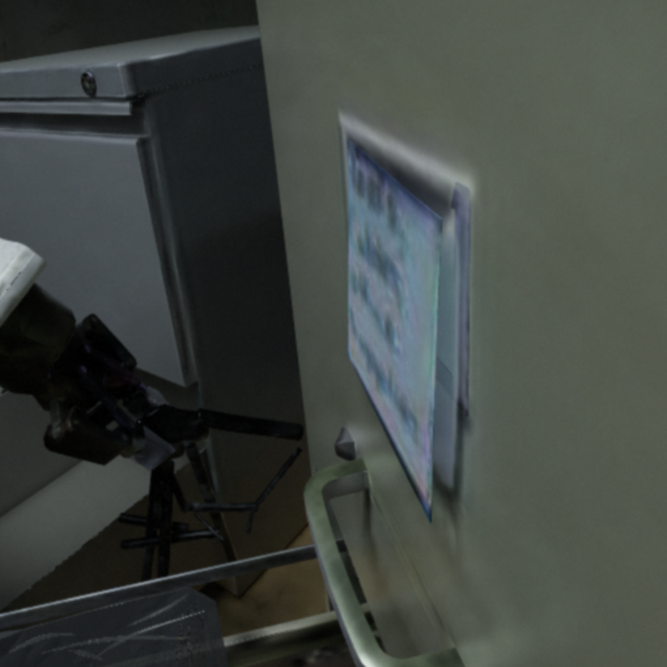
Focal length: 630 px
Question: Guess how far the paper note at (378, 301) is from the lens. Use millimetres.
Answer: 179 mm

Question: What is the true 3D distance from point (347, 564) to point (30, 368), in millimetres?
Answer: 267 mm

Question: Is point (301, 191) nearer to the point the photo was taken from than the small black tripod at (177, 425)? Return a boolean.
Answer: true

